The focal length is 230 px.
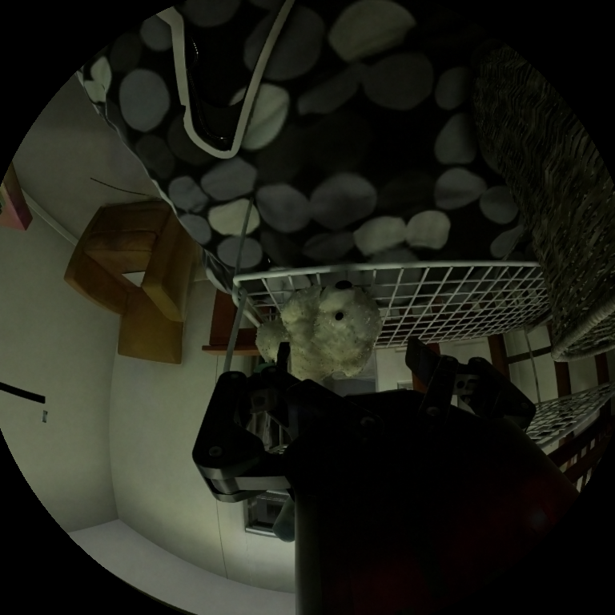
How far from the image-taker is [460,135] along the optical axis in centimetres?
17.5

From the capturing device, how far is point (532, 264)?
172 mm

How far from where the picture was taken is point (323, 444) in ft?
0.215

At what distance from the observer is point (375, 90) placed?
5.89 inches

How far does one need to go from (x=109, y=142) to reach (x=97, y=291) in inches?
35.08

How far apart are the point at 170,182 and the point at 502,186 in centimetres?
49.3

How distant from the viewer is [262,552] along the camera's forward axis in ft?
2.788

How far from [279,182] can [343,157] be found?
8.8 cm

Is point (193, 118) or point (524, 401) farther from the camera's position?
point (193, 118)

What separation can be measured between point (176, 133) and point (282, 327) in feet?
0.901

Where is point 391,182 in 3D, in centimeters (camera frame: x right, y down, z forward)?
(11.1, -16.6, 25.6)

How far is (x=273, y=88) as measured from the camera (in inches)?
5.94

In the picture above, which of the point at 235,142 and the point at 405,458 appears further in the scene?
the point at 235,142

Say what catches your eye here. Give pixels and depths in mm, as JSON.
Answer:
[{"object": "white hanger", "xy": [186, 98], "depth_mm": 136}, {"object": "armchair", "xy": [89, 271], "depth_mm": 915}, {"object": "black hanger", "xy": [223, 121], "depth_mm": 175}, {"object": "white wire shelf rack", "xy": [310, 270], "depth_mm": 208}, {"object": "plush toy", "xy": [340, 306], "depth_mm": 184}]

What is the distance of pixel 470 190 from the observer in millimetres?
252

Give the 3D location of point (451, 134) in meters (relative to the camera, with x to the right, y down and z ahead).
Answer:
(0.171, -0.205, 0.176)

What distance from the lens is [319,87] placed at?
14.9 centimetres
